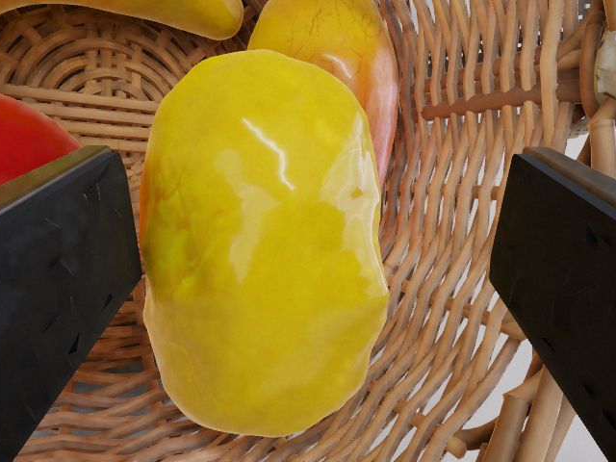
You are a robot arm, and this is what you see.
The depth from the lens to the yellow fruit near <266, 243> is 2.8 in.
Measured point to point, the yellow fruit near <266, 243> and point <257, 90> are 1.0 in apart.
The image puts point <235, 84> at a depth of 3.0 in.
